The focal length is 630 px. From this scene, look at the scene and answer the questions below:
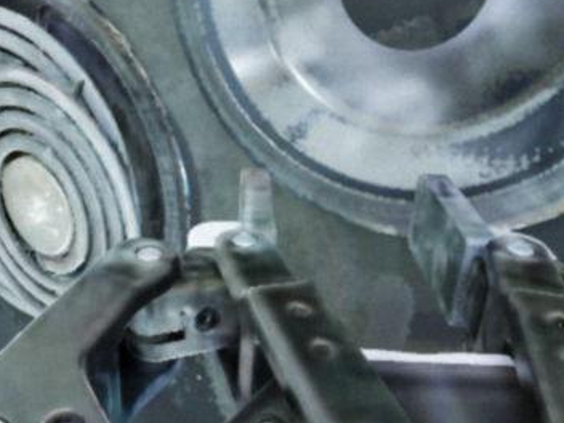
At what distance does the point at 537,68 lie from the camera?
221mm

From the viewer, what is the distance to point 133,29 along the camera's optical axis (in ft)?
0.877

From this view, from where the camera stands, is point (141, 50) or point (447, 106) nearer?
point (447, 106)

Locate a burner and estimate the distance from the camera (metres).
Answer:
(60, 215), 0.304 metres

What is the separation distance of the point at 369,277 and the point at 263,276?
151mm

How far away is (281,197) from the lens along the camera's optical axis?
0.866ft

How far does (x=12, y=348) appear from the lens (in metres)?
0.089

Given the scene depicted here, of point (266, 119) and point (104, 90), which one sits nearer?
point (266, 119)

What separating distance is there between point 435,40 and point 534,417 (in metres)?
0.175

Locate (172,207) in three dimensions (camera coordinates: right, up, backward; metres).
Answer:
(-0.052, 0.002, -0.293)

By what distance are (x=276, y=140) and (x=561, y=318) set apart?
16.6 centimetres

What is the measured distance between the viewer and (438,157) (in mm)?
241

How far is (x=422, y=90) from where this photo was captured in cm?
24.4

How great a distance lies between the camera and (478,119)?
0.775 feet

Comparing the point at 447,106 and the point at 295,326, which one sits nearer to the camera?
the point at 295,326

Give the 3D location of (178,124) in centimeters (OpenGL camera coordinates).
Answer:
(-4.6, 3.9, -27.5)

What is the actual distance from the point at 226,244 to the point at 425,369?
42 mm

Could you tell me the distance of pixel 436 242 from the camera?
155mm
